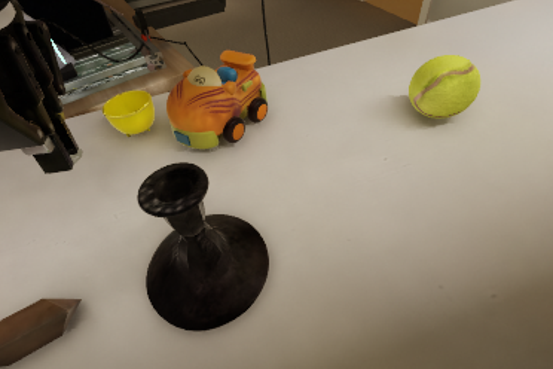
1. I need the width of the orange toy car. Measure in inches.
The width across the orange toy car works out to 4.7 inches.
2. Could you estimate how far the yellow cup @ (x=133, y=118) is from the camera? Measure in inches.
The yellow cup @ (x=133, y=118) is at a depth of 13.4 inches.
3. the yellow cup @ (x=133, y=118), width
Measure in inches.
The width of the yellow cup @ (x=133, y=118) is 2.4 inches.
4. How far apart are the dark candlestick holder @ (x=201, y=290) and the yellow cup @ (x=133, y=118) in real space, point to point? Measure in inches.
The segment joining the dark candlestick holder @ (x=201, y=290) and the yellow cup @ (x=133, y=118) has a length of 8.8 inches.
